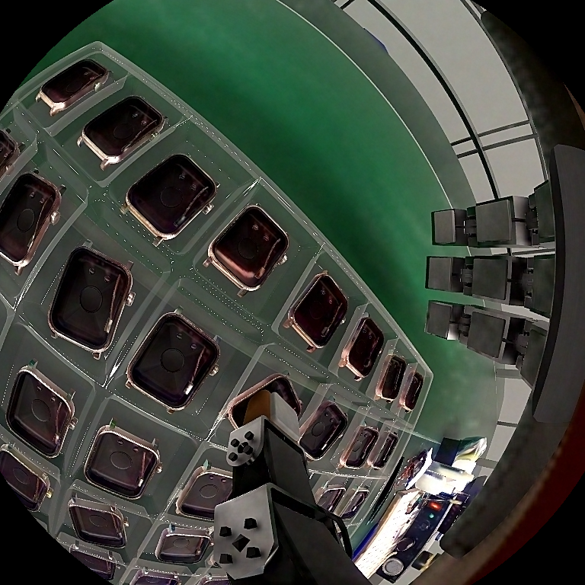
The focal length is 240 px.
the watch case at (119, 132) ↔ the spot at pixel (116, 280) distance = 89mm
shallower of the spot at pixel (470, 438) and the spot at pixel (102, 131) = the spot at pixel (102, 131)
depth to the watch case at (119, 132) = 88mm
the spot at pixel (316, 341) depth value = 160mm
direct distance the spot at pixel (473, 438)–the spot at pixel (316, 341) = 443mm
